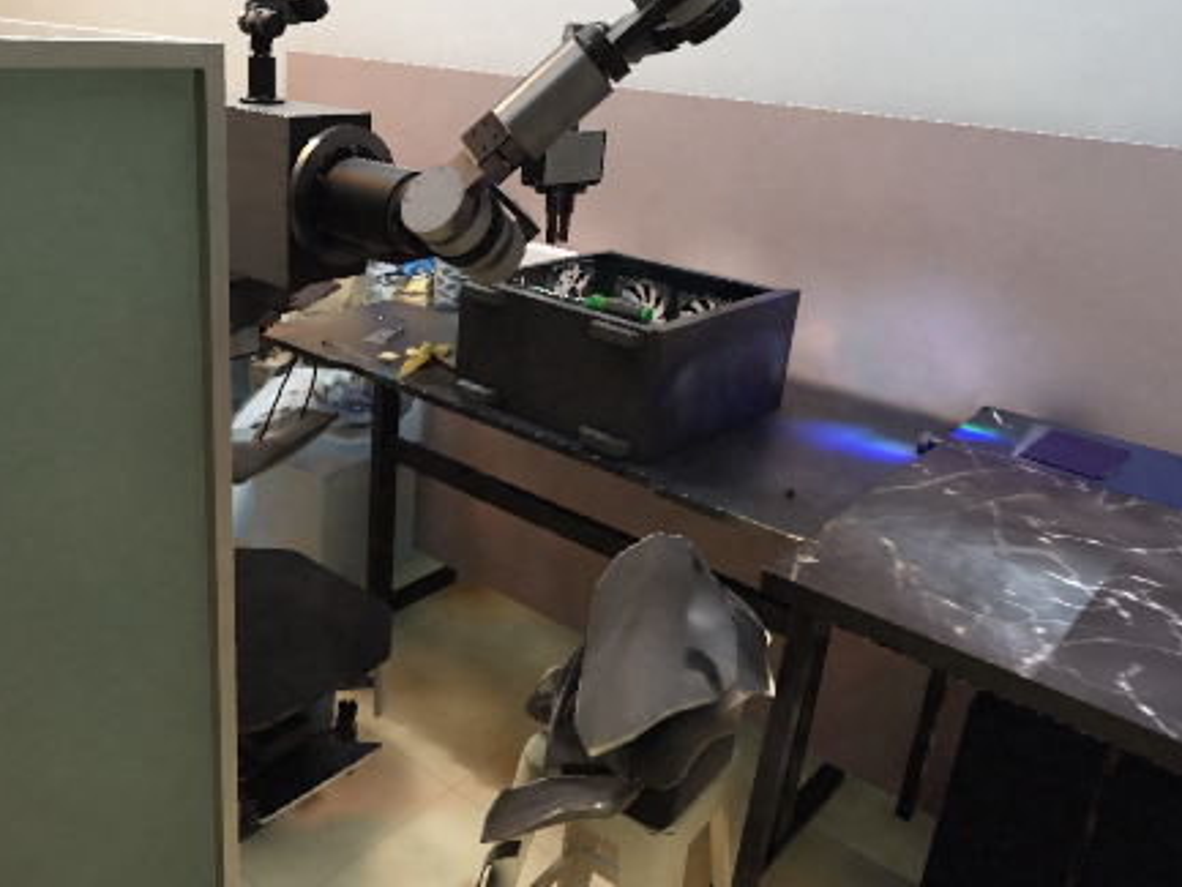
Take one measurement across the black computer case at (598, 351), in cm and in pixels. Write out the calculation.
Real size ≈ 57.4 cm
Opposite edges: (459, 320), (782, 392)
Size in the image = √((782 - 459)² + (392 - 320)²) = 331 px
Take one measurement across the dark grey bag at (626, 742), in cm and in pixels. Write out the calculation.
Real size ≈ 27.1 cm
Opposite edges: (538, 683), (701, 792)
Size in the image = √((701 - 538)² + (792 - 683)²) = 196 px
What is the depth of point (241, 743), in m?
1.865
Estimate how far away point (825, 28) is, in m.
1.818
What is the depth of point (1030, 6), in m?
1.602
